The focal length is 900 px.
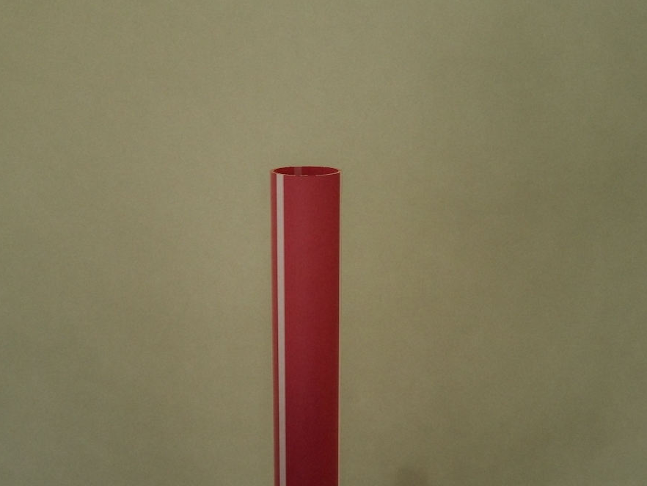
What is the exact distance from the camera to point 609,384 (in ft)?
0.503

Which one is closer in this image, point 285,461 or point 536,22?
point 285,461

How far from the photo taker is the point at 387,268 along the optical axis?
149 millimetres

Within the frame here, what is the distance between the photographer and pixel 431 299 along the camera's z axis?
150 mm

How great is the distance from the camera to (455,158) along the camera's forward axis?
147 millimetres

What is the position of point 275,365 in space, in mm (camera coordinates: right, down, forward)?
(-4, 11, 79)

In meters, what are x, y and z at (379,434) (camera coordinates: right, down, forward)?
(0.010, 0.033, 0.154)

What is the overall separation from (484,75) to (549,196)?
0.022 m

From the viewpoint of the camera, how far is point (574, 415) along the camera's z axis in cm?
15.4

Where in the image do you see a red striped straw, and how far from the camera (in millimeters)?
(297, 359), 78 millimeters

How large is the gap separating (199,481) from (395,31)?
82 millimetres

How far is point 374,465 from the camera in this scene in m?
0.155

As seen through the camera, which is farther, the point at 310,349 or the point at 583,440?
the point at 583,440

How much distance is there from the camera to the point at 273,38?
0.469 ft

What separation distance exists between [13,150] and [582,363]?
0.331 ft

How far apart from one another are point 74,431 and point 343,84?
0.243 feet

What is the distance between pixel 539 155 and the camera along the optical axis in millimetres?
147
